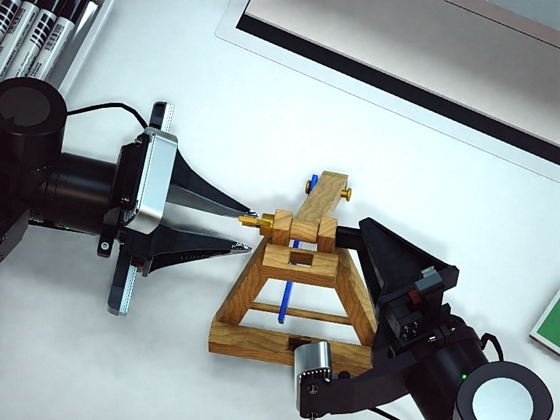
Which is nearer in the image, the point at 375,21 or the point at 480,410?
the point at 480,410

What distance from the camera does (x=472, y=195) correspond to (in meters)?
1.66

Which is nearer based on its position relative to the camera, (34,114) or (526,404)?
(526,404)

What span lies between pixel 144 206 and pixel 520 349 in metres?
0.33

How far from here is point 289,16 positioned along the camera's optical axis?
5.589 ft

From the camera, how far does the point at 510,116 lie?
1.67m

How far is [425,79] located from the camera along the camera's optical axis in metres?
1.68

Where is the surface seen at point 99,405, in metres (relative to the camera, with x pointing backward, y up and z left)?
(-1.626, -0.152, 0.141)

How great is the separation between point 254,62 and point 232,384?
0.27 meters

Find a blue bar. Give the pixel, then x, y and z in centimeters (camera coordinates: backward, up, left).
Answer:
(284, 306), at (-158.7, -7.4, -0.3)

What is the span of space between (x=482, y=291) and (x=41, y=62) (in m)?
0.40

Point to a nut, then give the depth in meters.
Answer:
[264, 225], 1.468 meters

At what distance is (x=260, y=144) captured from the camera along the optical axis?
1.68 metres

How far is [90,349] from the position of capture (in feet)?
5.37

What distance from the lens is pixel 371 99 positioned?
1.68m

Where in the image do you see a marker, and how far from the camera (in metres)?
(59, 37), 1.690 metres

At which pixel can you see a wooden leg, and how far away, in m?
(330,187), 1.603 m

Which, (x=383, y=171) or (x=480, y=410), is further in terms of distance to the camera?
(x=383, y=171)

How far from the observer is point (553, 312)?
1.62 m

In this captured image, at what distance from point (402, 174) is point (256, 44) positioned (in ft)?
0.53

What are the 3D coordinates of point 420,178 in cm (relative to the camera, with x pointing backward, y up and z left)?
(-166.4, 2.5, -11.2)
